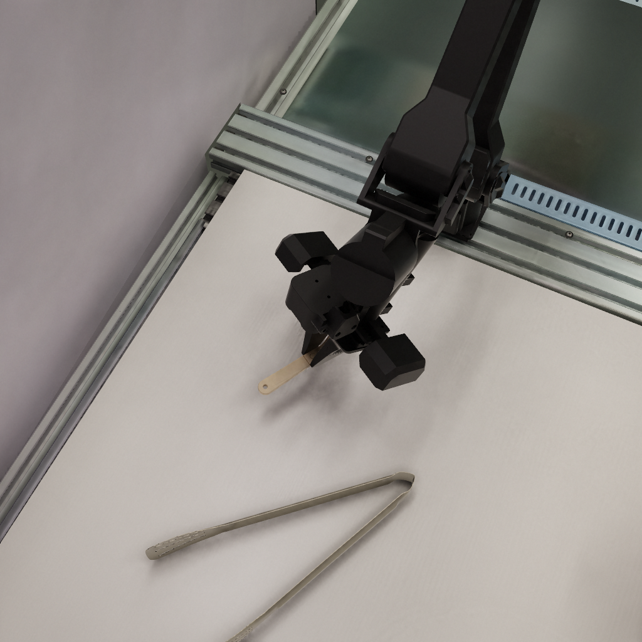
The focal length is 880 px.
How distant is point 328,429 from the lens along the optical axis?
928 mm

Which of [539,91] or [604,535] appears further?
[539,91]

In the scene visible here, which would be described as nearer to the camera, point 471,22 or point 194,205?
point 471,22

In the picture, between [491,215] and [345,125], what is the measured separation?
222 millimetres

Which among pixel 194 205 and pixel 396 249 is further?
pixel 194 205

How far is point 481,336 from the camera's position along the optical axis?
977 mm

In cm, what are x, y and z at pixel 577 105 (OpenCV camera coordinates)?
(32.9, -27.6, 113.1)

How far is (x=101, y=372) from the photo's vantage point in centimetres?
97.5

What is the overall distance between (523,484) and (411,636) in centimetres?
19.0

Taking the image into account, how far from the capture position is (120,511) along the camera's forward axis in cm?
88.9

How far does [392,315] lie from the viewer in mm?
990

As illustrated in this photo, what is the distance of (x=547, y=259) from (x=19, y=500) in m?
0.636

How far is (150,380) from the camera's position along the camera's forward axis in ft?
3.136

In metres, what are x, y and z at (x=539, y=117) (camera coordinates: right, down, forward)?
(0.278, -0.258, 1.122)

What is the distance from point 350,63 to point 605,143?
34.5 cm

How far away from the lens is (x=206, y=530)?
85.3cm

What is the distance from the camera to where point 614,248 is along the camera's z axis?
102.8cm
